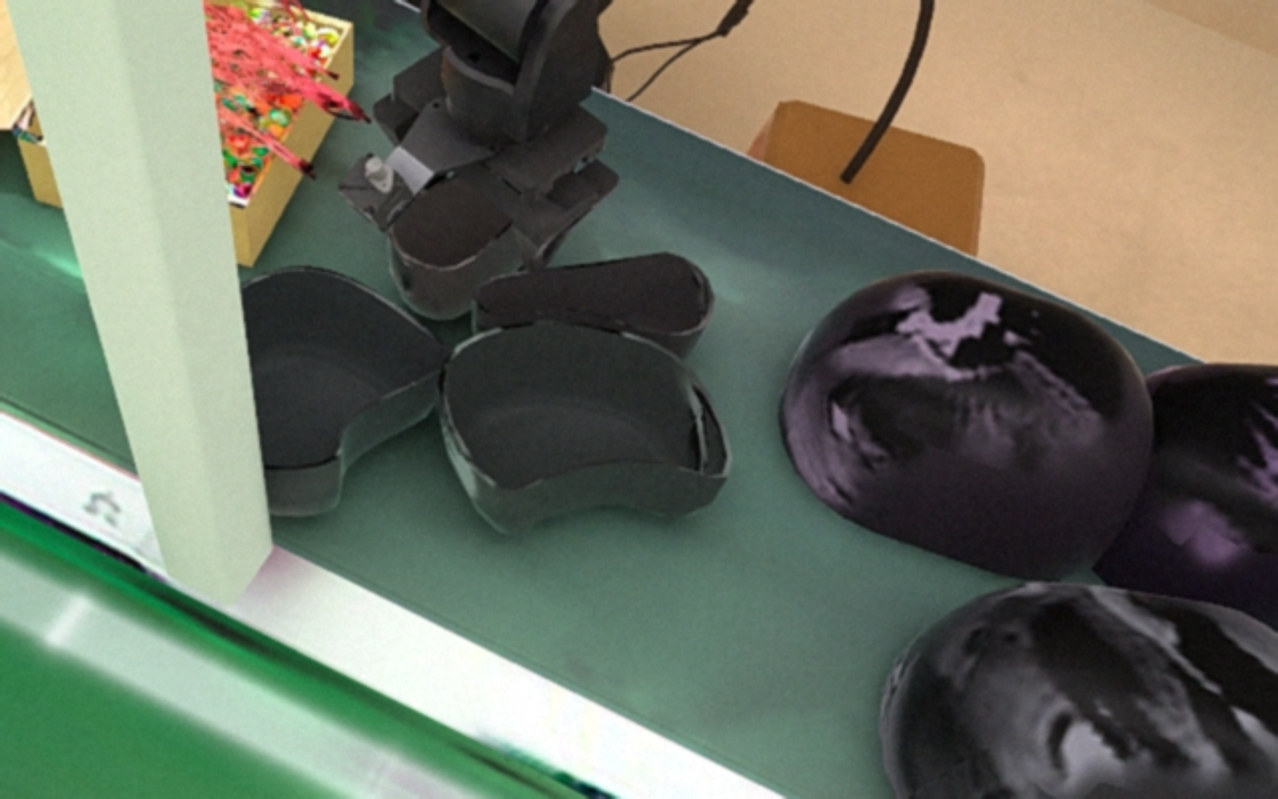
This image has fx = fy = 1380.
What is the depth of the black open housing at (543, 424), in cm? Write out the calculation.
Physical size ≈ 14.9 cm
Endpoints: (443, 434), (716, 408)
Size in the image = √((716 − 443)² + (434 − 408)²) = 274 px
Distance from the camera = focal length × physical size / size in the image = 1380 × 14.9 / 274 = 75.0 cm
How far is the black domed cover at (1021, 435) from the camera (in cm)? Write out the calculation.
Physical size ≈ 20.4 cm
Endpoints: (793, 360), (1145, 477)
Size in the image = √((1145 − 793)² + (477 − 360)²) = 371 px
Distance from the camera = focal length × physical size / size in the image = 1380 × 20.4 / 371 = 75.9 cm
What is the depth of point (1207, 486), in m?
0.749
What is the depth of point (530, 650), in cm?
71.6
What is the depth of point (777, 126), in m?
1.335
